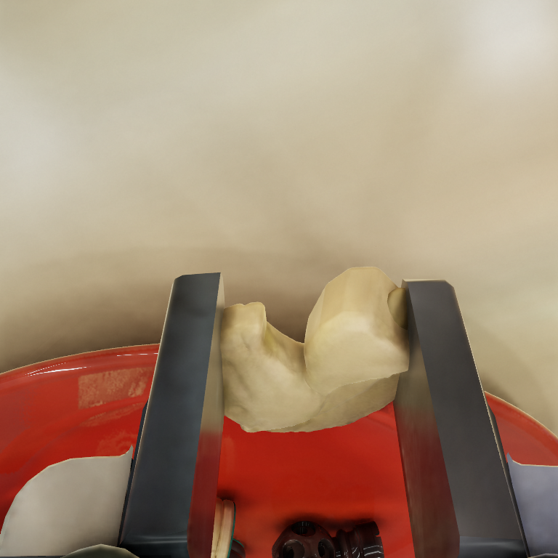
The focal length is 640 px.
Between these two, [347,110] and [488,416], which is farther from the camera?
[347,110]

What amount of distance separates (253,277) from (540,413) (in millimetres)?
117

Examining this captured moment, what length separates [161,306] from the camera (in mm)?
180

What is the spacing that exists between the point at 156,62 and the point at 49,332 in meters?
0.094

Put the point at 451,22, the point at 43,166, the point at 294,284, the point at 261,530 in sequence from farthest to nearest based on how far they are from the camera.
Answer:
the point at 261,530 > the point at 294,284 > the point at 43,166 > the point at 451,22

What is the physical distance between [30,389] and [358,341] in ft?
0.380

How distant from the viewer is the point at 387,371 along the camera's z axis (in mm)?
83

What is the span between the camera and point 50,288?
175 mm

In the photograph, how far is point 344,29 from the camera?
0.124m

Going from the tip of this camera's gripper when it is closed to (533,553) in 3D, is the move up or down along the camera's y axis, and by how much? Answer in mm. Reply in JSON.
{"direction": "down", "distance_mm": 20}

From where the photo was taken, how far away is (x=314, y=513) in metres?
0.261

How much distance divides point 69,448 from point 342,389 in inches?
6.51

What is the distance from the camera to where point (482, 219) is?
0.520 ft

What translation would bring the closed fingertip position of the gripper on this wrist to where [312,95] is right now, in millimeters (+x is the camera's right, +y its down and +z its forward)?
(3, -45, 41)

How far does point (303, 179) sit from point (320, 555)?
0.171 meters

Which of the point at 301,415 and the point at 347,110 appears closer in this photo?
the point at 301,415

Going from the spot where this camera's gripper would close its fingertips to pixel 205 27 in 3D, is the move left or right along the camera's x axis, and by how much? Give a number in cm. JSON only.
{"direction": "left", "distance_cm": 1.9}

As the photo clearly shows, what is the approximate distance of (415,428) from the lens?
0.078 metres

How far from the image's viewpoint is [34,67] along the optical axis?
0.130 m

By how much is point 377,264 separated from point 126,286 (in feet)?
0.224

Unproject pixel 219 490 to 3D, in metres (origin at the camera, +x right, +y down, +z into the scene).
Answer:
(-0.023, 0.081, 0.246)

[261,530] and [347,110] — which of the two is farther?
[261,530]

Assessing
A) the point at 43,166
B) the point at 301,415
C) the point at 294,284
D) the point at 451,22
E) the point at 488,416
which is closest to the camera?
the point at 488,416

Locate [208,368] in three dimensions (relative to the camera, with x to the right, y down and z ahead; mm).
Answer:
(-8, 10, 73)

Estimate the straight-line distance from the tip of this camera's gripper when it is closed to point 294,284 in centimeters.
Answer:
8.1

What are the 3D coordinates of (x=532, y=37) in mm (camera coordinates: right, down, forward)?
(50, -48, 126)

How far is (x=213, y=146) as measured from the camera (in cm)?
14.3
